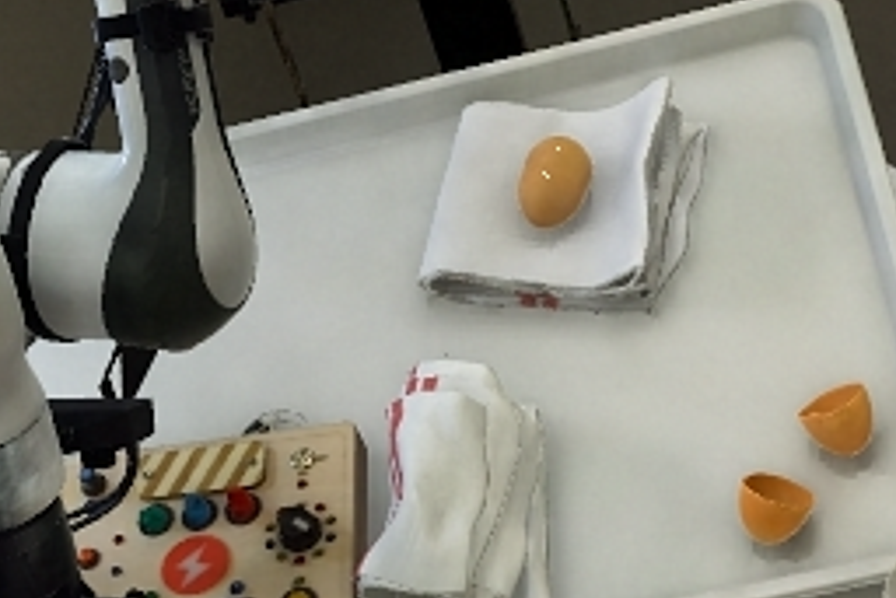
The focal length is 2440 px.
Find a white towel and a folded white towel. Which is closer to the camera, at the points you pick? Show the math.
White towel: pixel (446, 515), depth ≈ 140.7 cm
Folded white towel: pixel (484, 236), depth ≈ 155.8 cm
Compare the depths: 140.7 < 155.8
Closer to the camera: white towel
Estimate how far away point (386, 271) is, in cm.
160.2
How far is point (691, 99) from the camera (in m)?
1.62
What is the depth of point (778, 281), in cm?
152.5
